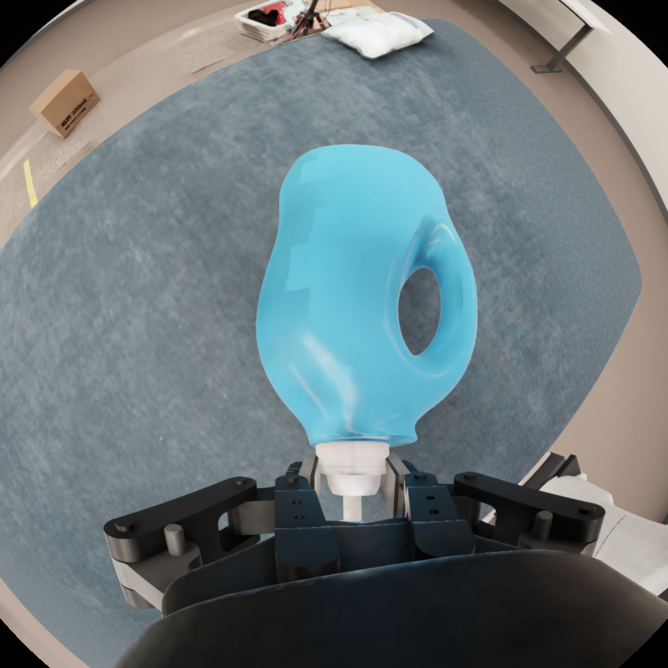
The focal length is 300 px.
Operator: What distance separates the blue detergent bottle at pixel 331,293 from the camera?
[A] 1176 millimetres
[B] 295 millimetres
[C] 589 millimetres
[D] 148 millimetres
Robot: [D]
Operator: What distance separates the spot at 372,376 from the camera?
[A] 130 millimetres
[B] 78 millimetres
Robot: [A]
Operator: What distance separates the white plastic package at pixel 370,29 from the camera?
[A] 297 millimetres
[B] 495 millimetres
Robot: [A]
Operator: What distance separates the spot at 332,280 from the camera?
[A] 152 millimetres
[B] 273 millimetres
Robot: [A]
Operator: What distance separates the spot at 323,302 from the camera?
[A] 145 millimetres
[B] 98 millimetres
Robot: [A]
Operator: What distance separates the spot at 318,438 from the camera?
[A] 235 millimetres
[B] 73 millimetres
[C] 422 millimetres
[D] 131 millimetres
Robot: [D]
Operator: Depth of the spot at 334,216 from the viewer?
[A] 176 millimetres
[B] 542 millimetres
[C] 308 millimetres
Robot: [A]
